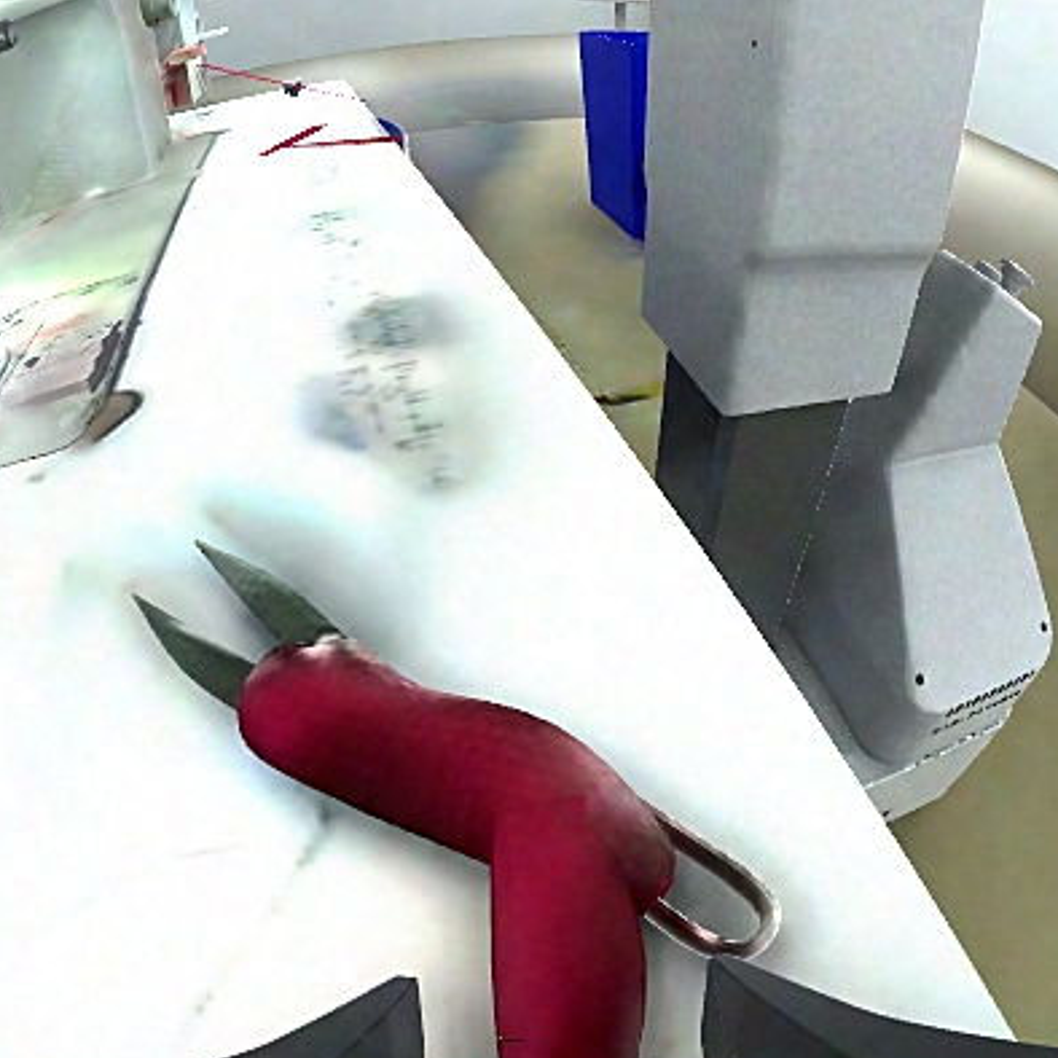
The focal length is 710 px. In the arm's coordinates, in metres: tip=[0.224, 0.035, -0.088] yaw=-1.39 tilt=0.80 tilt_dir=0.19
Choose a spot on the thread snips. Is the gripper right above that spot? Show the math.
Thread snips: pixel (388, 745)
Where the gripper would land: (562, 1013)
Offset right in the picture ≈ -0.027 m
Offset up in the picture ≈ 0.041 m
Picture right, in the arm's axes = (cos(yaw), sin(yaw)) = (cos(-1.39), sin(-1.39)) = (0.180, -0.984)
Picture up, in the arm's axes = (-sin(yaw), cos(yaw)) = (0.984, 0.180)
Move = offset right × picture right + offset up × picture up = -0.027 × (0.180, -0.984) + 0.041 × (0.984, 0.180) = (0.035, 0.034) m
Goal = tip + move = (0.224, 0.035) + (0.035, 0.034) = (0.259, 0.069) m
Length of the move = √(0.035² + 0.034²) = 0.049 m
Lined up (within 0.02 m)? 0.049 ≥ 0.02, so no
